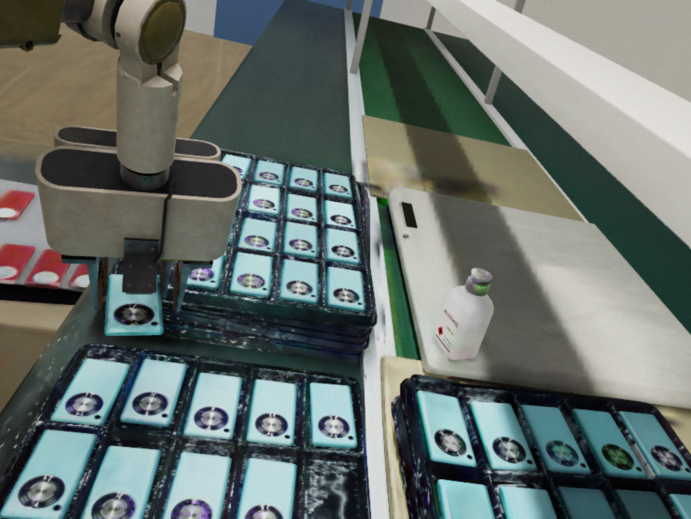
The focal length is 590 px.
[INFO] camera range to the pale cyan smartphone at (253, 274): 0.872 m
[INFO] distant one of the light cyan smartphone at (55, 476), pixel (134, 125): The light cyan smartphone at (55, 476)
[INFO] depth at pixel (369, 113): 2.056 m
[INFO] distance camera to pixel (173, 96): 0.416 m
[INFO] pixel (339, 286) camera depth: 0.891 m
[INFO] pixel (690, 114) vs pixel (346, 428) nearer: Pixel (690, 114)
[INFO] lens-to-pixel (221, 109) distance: 1.743 m
